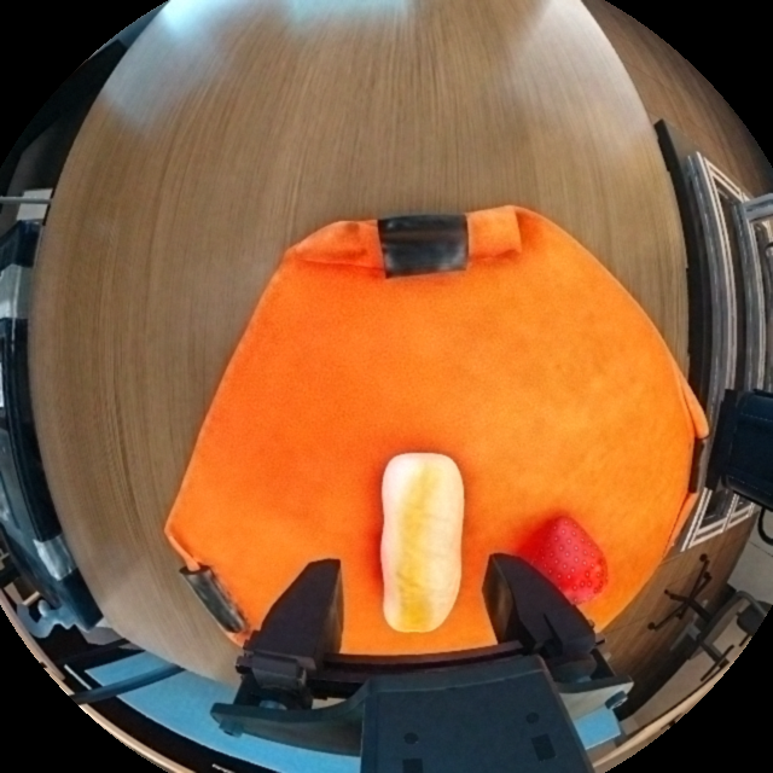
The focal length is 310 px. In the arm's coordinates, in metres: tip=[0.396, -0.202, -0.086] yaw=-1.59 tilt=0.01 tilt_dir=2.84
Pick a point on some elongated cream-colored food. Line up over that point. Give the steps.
Elongated cream-colored food: at (424, 545)
Spot straight below the gripper: (414, 570)
Error right in the image: about 0.003 m
Error up in the image: about 0.012 m
Image right, in the arm's axes = (cos(yaw), sin(yaw)) = (cos(-1.59), sin(-1.59)) = (-0.019, -1.000)
Image up, in the arm's axes = (-sin(yaw), cos(yaw)) = (1.000, -0.019)
Move = error right * image right + error up * image up = 0.003 * (-0.019, -1.000) + 0.012 * (1.000, -0.019) = (0.012, -0.003) m
New position = tip + move = (0.396, -0.202) + (0.012, -0.003) = (0.408, -0.205) m
Length of the move = sqrt(0.012^2 + (-0.003)^2) = 0.012 m
Already lined up (within 0.02 m)? 0.012 < 0.02, so yes
